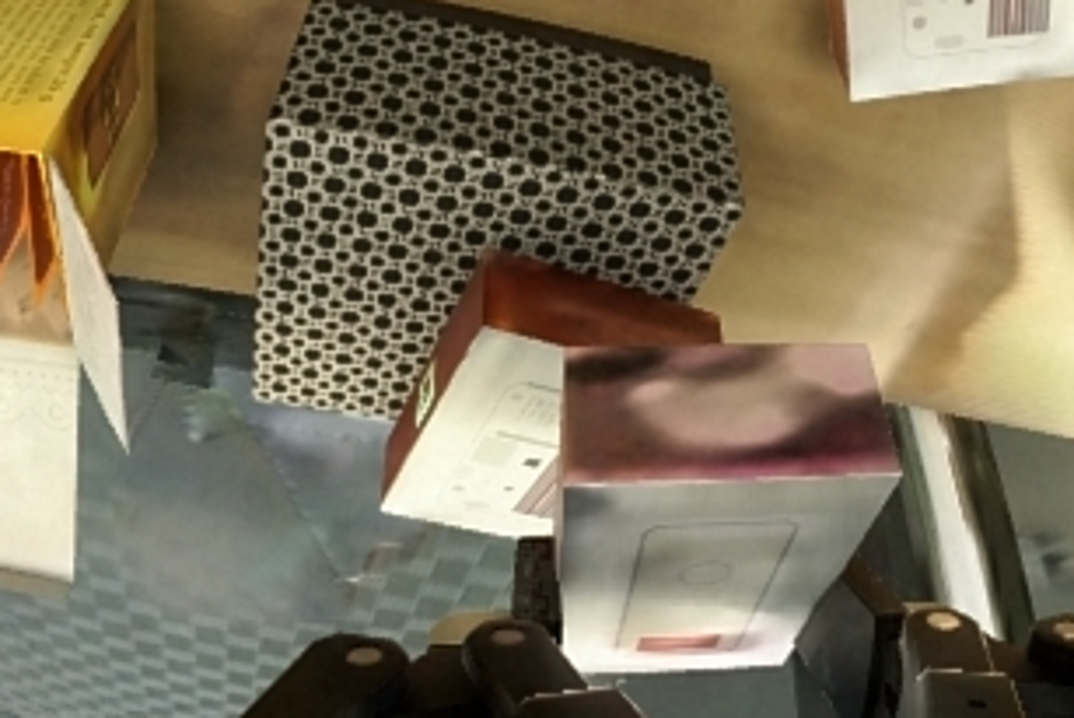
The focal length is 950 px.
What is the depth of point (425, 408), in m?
0.252
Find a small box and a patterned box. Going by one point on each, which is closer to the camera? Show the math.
Small box: pixel (655, 541), depth ≈ 13.4 cm
Patterned box: pixel (540, 124), depth ≈ 21.3 cm
Depths: 13.4 < 21.3
Closer: small box
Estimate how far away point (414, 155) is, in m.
0.203
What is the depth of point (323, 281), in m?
0.237
